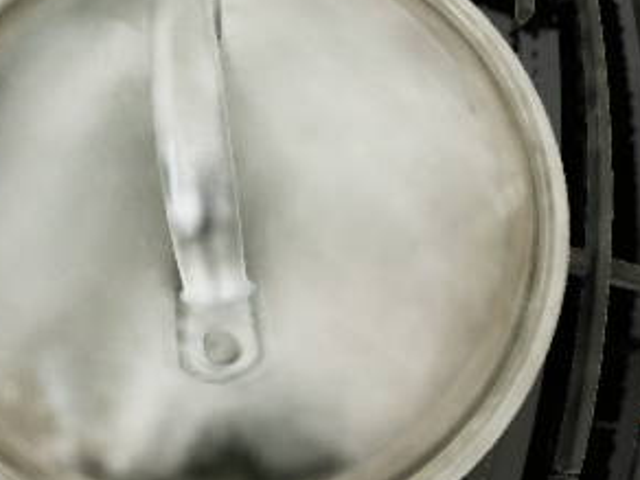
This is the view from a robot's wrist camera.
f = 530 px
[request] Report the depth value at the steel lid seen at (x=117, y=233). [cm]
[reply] 10.9 cm
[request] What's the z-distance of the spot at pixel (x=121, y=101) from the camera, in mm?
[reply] 117 mm
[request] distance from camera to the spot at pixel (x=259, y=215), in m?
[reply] 0.114 m
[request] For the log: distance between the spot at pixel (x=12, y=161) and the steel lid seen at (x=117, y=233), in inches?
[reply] 1.4 in
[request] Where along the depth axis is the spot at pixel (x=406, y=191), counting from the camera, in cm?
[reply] 12.5 cm
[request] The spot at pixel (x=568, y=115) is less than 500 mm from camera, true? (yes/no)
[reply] yes
